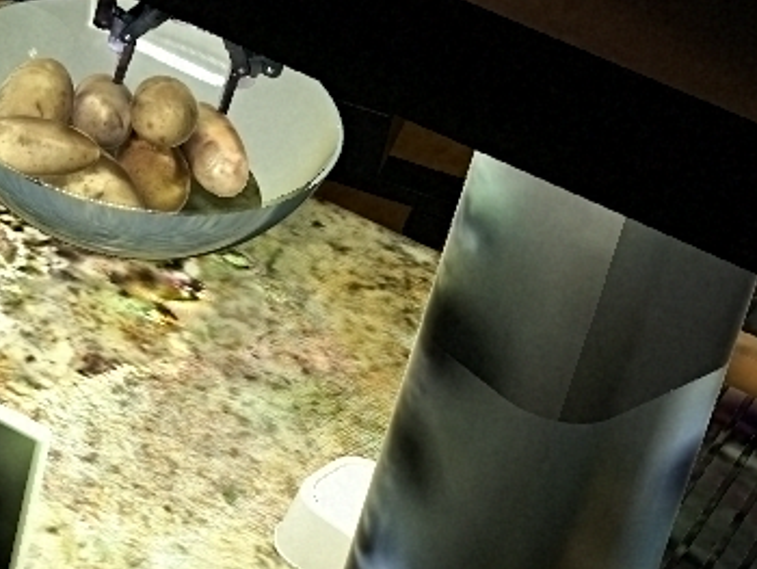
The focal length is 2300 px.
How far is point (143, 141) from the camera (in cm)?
167.1
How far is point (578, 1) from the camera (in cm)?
94.8
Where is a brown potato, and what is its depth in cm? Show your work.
Pixel: (178, 117)
Edge pixels: (130, 111), (198, 111)
Apparent size = 198 - 130 = 68 px
Real size ≈ 5.0 cm
Depth = focal length * real size / apparent size = 2300 * 5.0 / 68 = 169.1 cm
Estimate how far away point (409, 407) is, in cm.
114.2
